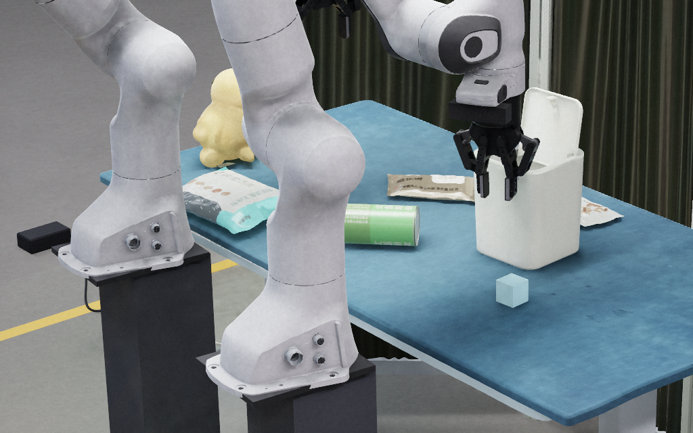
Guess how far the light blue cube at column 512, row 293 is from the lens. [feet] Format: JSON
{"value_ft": 10.6}

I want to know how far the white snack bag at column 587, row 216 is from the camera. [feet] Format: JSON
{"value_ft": 11.6}

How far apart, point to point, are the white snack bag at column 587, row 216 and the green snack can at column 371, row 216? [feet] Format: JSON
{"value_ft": 1.2}

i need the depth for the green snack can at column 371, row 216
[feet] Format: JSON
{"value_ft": 11.3}

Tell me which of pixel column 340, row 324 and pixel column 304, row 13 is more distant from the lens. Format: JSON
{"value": "pixel column 304, row 13"}

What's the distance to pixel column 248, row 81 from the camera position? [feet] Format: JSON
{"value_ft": 9.4}

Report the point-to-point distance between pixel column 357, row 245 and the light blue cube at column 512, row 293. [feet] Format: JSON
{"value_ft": 1.1}

